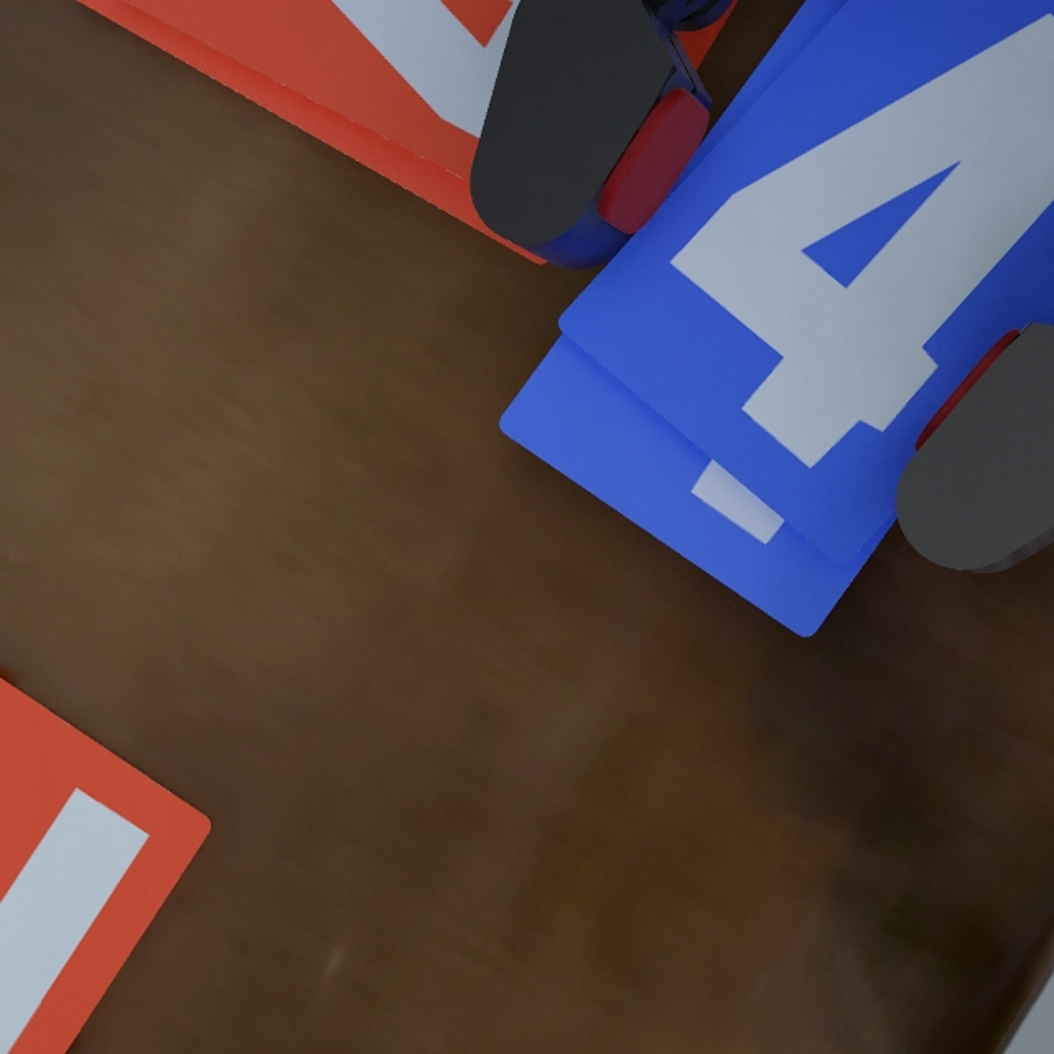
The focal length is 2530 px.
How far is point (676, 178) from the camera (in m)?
0.521
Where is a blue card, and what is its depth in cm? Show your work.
Pixel: (705, 514)
Edge pixels: (540, 363), (853, 577)
Size in pixels = sqrt((853 - 540)^2 + (577 - 363)^2) = 379 px
True size: about 7.8 cm
Depth = focal length * true size / size in pixels = 2530 * 7.8 / 379 = 52.1 cm
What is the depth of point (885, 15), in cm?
52.8
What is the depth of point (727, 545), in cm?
51.1
